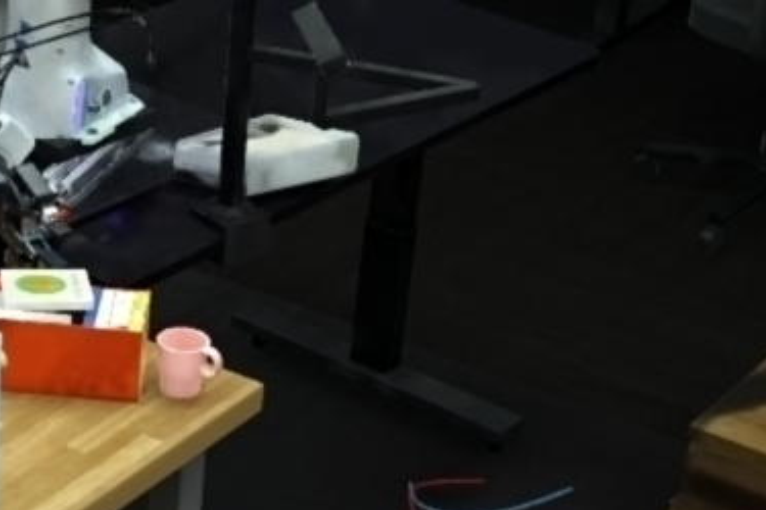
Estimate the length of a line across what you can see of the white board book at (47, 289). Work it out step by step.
Physical size ≈ 10.4 cm
Edges: (2, 289), (91, 289)
Size in the image = 91 − 2 = 89 px
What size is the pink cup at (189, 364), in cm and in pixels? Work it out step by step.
Physical size ≈ 8.2 cm
Edges: (189, 328), (189, 397)
Size in the image = 397 − 328 = 69 px
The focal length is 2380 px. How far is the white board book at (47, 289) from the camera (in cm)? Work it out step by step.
Depth = focal length × physical size / size in the image = 2380 × 10.4 / 89 = 278.1 cm
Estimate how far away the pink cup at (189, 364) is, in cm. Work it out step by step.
Depth = focal length × physical size / size in the image = 2380 × 8.2 / 69 = 282.8 cm
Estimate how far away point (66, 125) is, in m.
3.206
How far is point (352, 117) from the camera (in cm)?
289.7
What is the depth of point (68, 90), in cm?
318.5
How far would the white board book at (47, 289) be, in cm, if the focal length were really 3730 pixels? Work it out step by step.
Depth = focal length × physical size / size in the image = 3730 × 10.4 / 89 = 435.9 cm
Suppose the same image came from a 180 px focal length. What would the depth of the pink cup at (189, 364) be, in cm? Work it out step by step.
Depth = focal length × physical size / size in the image = 180 × 8.2 / 69 = 21.4 cm
